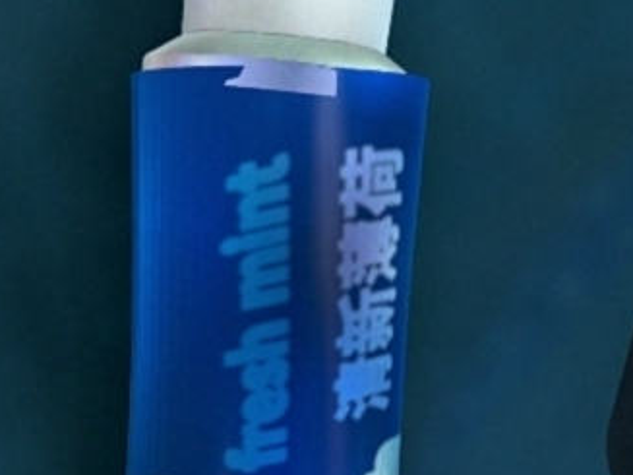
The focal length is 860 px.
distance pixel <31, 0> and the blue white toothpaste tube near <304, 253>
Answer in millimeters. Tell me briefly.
59 mm
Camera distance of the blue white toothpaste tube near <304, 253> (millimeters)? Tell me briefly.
The depth is 98 mm.
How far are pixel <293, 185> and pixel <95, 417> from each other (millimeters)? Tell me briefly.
Best guess: 57 mm.
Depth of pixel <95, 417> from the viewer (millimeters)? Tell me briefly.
That's 130 mm.
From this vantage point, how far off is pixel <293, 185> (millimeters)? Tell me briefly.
Looks like 96 mm.
